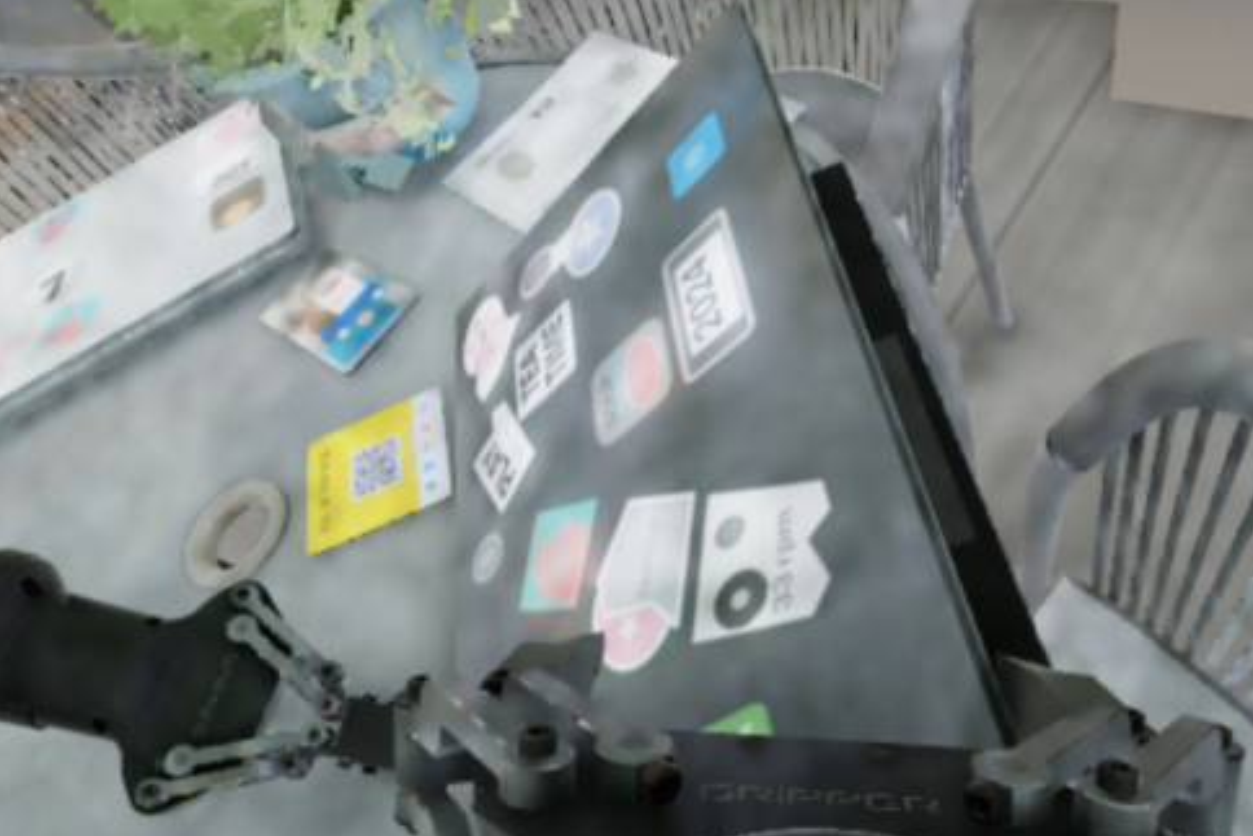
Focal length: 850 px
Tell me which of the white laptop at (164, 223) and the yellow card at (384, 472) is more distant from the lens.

The white laptop, I'd say.

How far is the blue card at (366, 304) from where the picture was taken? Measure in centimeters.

55.7 centimeters from the camera.

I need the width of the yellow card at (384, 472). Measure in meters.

About 0.091 meters, judging by the image.

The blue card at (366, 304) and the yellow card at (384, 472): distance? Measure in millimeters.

I'd say 142 millimeters.

